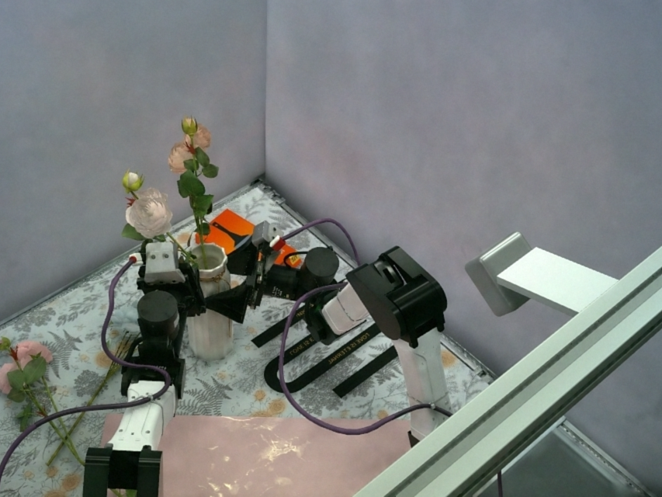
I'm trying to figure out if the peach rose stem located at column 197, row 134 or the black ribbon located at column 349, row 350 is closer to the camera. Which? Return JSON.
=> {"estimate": "peach rose stem"}
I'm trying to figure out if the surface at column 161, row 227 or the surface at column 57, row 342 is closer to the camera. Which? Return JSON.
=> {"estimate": "surface at column 161, row 227"}
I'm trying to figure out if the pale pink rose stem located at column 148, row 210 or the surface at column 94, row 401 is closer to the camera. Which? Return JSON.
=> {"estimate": "pale pink rose stem located at column 148, row 210"}
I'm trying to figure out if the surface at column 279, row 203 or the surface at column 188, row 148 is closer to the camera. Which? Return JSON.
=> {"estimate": "surface at column 188, row 148"}
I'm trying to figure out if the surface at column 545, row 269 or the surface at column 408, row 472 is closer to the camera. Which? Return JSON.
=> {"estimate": "surface at column 408, row 472"}
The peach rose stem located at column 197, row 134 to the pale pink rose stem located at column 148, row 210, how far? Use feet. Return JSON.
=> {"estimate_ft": 0.5}
